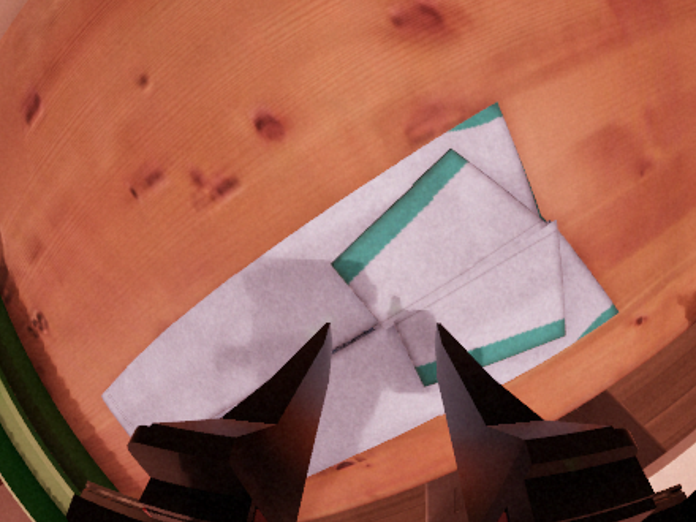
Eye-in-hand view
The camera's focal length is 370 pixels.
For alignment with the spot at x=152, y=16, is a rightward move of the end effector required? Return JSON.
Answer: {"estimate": false}
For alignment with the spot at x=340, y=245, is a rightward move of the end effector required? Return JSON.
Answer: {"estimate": false}
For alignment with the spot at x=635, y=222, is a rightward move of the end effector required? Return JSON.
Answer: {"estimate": true}
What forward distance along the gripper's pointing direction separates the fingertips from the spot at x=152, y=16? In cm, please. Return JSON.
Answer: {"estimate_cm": 20.1}
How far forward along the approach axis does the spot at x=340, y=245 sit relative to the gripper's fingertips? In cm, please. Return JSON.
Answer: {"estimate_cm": 10.4}
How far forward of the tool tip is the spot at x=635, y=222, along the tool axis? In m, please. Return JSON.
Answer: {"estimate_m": 0.106}
